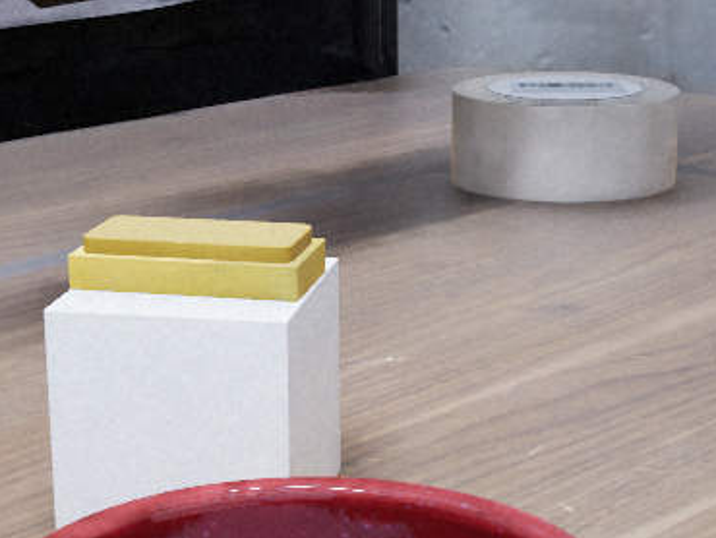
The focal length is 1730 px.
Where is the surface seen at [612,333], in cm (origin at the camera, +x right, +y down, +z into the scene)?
(9.5, 2.4, 65.3)

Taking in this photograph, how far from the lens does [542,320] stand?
67.1 centimetres

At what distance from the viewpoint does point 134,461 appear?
1.494ft

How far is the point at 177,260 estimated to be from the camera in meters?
0.459

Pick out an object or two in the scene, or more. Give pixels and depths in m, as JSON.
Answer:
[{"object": "small yellow block", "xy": [208, 254], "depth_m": 0.459}, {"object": "cream tape roll", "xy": [589, 128], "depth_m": 0.857}]

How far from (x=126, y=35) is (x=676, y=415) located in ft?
2.188

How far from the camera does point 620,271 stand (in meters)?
0.740

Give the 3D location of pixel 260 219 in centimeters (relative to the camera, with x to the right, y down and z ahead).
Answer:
(-4.7, -2.4, 84.0)

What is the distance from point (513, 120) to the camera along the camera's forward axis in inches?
34.02

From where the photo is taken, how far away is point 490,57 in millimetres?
1335

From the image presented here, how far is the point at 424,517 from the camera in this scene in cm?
28.8

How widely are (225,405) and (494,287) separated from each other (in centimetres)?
28.7

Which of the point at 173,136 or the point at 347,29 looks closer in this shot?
the point at 173,136

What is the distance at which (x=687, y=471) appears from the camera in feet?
1.695

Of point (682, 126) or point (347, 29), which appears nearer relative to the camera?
point (682, 126)

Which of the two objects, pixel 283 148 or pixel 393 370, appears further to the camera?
pixel 283 148

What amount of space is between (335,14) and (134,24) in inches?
7.53

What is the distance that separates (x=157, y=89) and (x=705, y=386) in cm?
62.1
